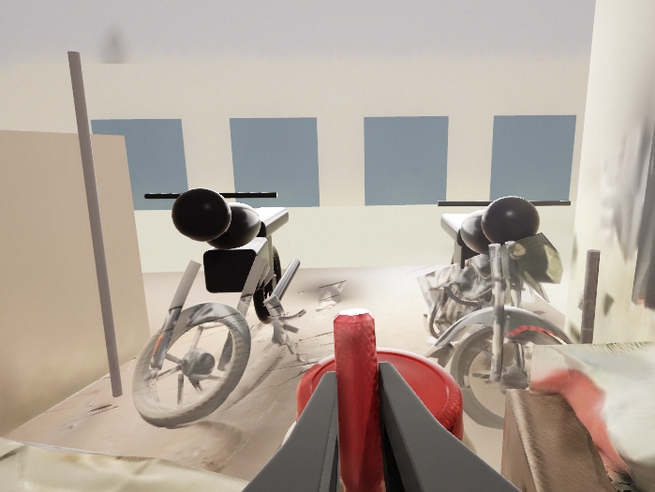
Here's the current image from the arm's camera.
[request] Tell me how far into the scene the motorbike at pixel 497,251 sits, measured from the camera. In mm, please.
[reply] Looks like 1798 mm.
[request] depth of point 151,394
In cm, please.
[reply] 185.9 cm, roughly.
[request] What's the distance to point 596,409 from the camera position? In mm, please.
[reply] 253 mm.
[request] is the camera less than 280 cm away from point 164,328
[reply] Yes
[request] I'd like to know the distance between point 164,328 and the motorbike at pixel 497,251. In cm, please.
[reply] About 142.6 cm, straight-line.
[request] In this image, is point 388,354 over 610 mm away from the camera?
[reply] No
